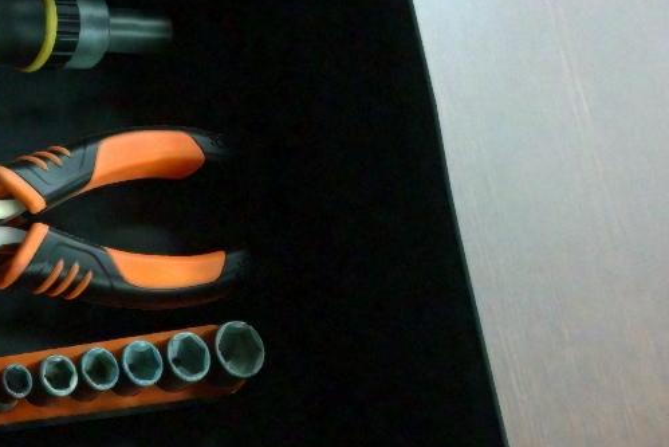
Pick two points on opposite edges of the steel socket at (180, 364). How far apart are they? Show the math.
True size ~ 1.3 cm
Endpoints: (169, 337), (188, 384)
Size in the image = sqrt((188 - 169)**2 + (384 - 337)**2) = 51 px
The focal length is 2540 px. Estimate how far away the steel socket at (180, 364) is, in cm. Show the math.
Depth = focal length * true size / size in the image = 2540 * 1.3 / 51 = 64.7 cm
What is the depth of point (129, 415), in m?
0.680
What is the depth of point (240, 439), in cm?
69.5
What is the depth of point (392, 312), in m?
0.682
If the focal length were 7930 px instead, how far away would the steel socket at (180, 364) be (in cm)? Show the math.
Depth = focal length * true size / size in the image = 7930 * 1.3 / 51 = 202.1 cm
